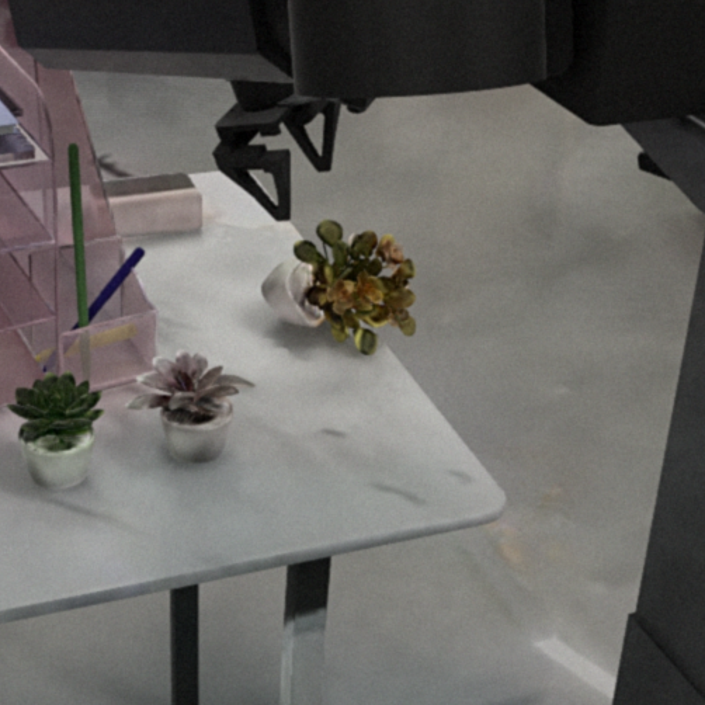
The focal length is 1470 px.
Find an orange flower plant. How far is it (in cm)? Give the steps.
Location: (304, 292)
Edges: (289, 258), (408, 307)
Size in pixels = sqrt((408 - 289)^2 + (307 - 258)^2) = 129 px
Physical size: about 12.3 cm
Depth = focal length * physical size / size in pixels = 1470 * 12.3 / 129 = 140.2 cm
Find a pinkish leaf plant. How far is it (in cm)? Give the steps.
Location: (191, 420)
Edges: (139, 375), (230, 430)
Size in pixels = sqrt((230 - 139)^2 + (430 - 375)^2) = 106 px
Physical size: about 8.8 cm
Depth = focal length * physical size / size in pixels = 1470 * 8.8 / 106 = 122.0 cm
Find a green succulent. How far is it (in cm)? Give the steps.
Location: (51, 416)
Edges: (46, 373), (81, 481)
Size in pixels = sqrt((81 - 46)^2 + (481 - 373)^2) = 114 px
Physical size: about 9.3 cm
Depth = focal length * physical size / size in pixels = 1470 * 9.3 / 114 = 119.9 cm
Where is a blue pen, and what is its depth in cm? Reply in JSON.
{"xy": [138, 256], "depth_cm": 133.6}
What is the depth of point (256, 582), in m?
2.235
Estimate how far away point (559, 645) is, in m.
2.139
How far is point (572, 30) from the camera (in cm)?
69.1
